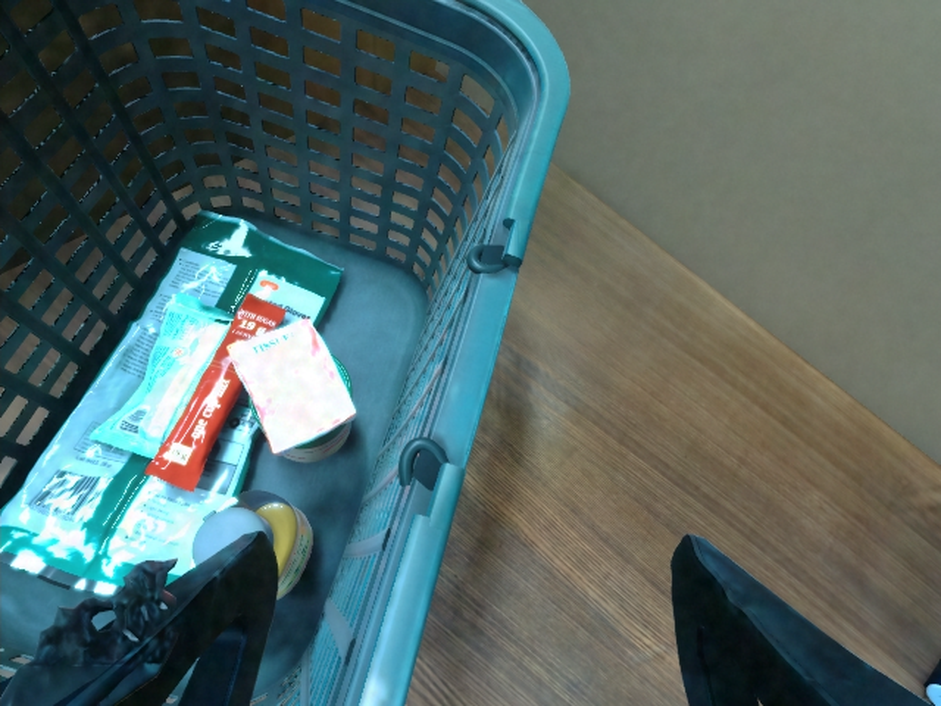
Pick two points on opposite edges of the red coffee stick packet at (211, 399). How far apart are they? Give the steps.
Physical size ~ 15.3 cm
Opposite edges: (168, 483), (263, 300)
Apparent size = sqrt((263 - 168)**2 + (483 - 300)**2) = 206 px
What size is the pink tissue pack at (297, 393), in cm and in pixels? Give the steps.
Physical size ~ 7.5 cm
Opposite edges: (269, 332), (318, 438)
Apparent size = sqrt((318 - 269)**2 + (438 - 332)**2) = 117 px
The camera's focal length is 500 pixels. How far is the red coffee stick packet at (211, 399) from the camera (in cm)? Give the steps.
Depth = focal length * physical size / apparent size = 500 * 15.3 / 206 = 37.1 cm
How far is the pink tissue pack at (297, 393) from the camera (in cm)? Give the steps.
Depth = focal length * physical size / apparent size = 500 * 7.5 / 117 = 32.1 cm
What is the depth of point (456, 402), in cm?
18.6
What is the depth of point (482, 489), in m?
0.449
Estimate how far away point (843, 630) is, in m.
0.468
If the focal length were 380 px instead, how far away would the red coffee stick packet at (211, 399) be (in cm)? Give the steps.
Depth = focal length * physical size / apparent size = 380 * 15.3 / 206 = 28.2 cm
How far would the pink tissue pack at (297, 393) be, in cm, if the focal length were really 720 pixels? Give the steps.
Depth = focal length * physical size / apparent size = 720 * 7.5 / 117 = 46.2 cm
